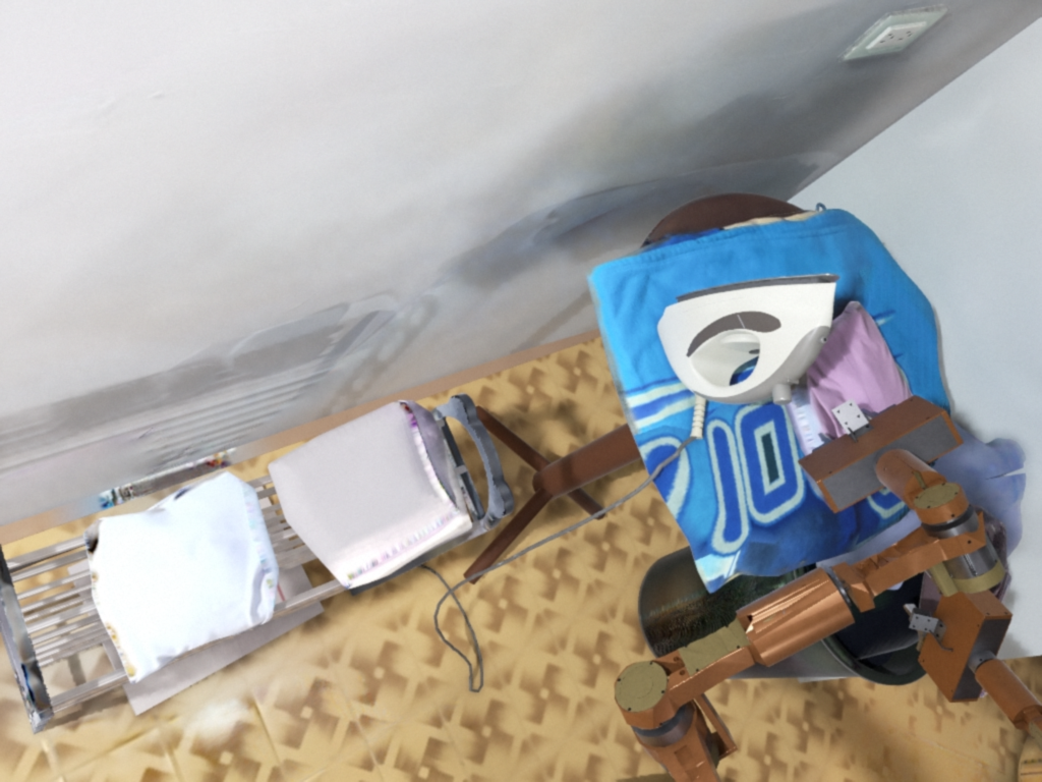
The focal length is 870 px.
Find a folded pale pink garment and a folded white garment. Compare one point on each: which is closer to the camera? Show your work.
Folded pale pink garment: at (339, 485), depth ≈ 108.6 cm
Folded white garment: at (179, 555), depth ≈ 96.0 cm
Compare the depths: 96.0 < 108.6
Closer to the camera: folded white garment
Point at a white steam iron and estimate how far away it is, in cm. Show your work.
Pixel: (793, 313)
Edge pixels: (741, 281), (780, 405)
Apparent size = sqrt((780 - 741)^2 + (405 - 281)^2) = 130 px
Actual size ≈ 14.7 cm
Depth = focal length * actual size / apparent size = 870 * 14.7 / 130 = 98.4 cm
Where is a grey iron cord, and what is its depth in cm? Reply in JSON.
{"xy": [628, 496], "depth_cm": 107.7}
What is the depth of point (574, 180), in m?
1.12
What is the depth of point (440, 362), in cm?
182.2
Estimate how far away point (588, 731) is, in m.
1.86
